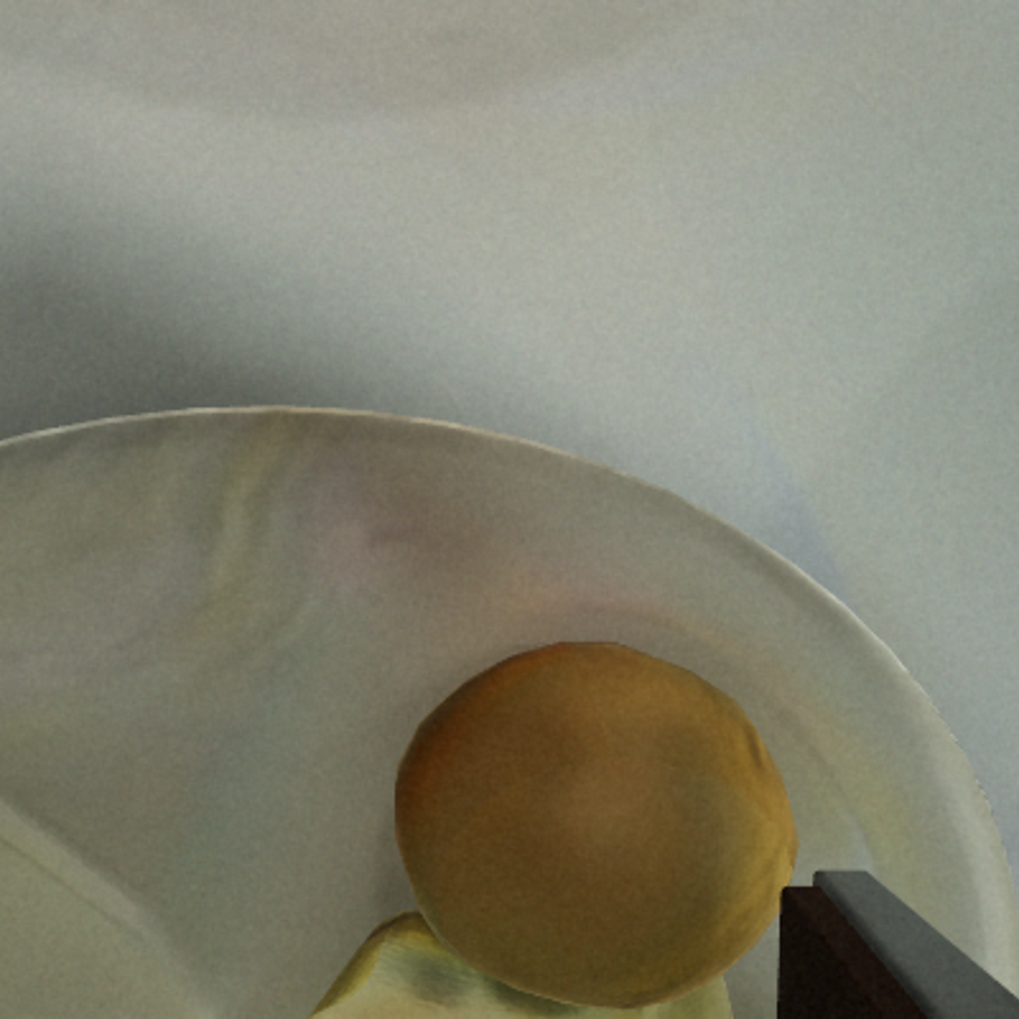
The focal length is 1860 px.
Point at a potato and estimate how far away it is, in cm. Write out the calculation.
Location: (564, 811)
Edge pixels: (422, 914), (763, 743)
Apparent size = √((763 - 422)² + (914 - 743)²) = 381 px
Physical size ≈ 5.4 cm
Depth = focal length · physical size / apparent size = 1860 · 5.4 / 381 = 26.4 cm
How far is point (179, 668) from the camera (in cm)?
28.4
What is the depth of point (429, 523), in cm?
25.8
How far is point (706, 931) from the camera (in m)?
0.255
